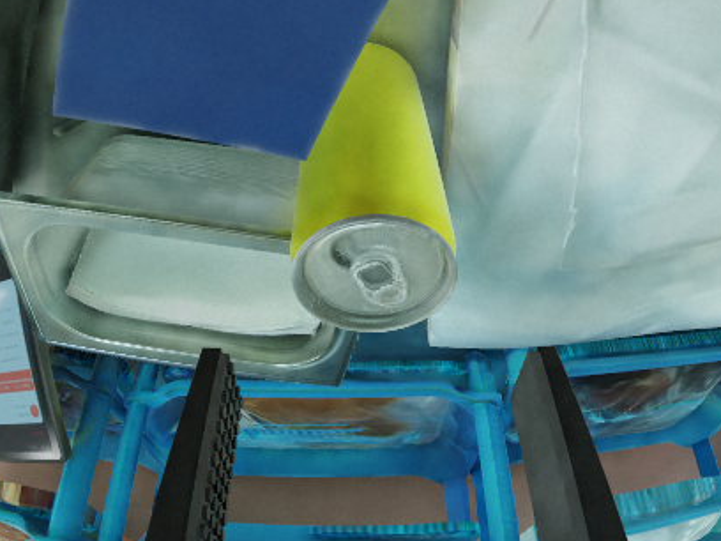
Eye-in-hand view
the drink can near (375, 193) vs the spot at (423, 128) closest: the drink can near (375, 193)
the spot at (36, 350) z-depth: 29 centimeters
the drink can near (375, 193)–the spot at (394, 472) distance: 44 centimeters
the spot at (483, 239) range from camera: 30 centimeters
